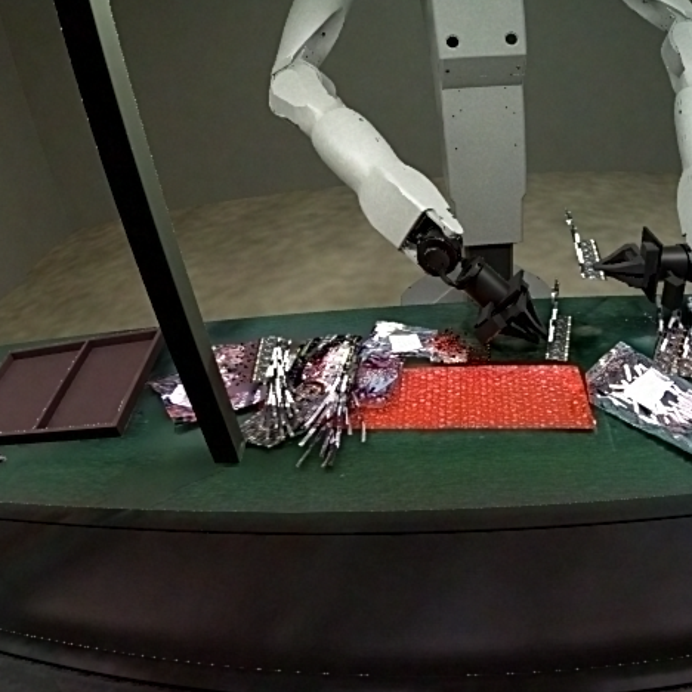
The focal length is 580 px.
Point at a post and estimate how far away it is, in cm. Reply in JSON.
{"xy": [89, 43], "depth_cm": 46.1}
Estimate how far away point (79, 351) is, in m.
1.147
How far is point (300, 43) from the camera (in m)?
0.966
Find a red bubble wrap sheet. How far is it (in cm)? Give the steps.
Location: (550, 386)
Edge pixels: (389, 397), (587, 397)
Span in pixels = 587 - 389 = 198 px
Actual span ~ 29.7 cm
Depth = focal length * actual span / span in pixels = 580 * 29.7 / 198 = 87.0 cm
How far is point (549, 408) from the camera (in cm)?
79.4
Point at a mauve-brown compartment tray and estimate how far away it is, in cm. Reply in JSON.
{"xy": [43, 388], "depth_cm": 106.1}
